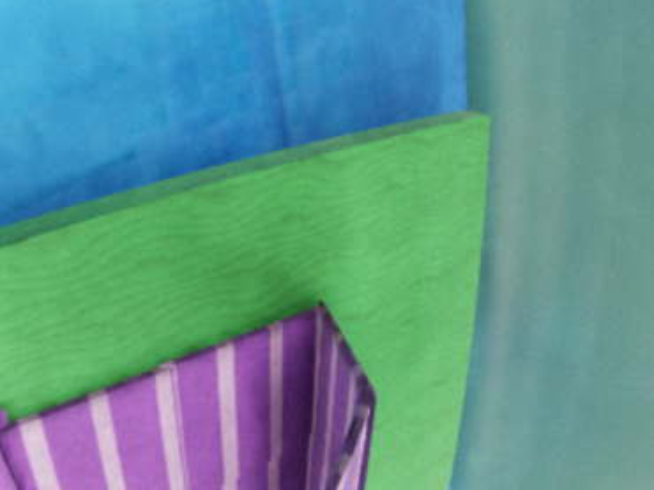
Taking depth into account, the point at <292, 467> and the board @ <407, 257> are 5 inches apart.
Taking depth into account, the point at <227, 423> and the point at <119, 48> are 7 inches apart.
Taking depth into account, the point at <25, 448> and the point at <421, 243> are 9 inches apart.
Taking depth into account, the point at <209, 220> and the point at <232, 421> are 3 inches apart.
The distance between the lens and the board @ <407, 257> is 12 inches.
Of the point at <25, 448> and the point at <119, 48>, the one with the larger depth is the point at <119, 48>.
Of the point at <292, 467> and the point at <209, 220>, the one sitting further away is the point at <292, 467>.
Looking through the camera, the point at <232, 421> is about 9 inches away.
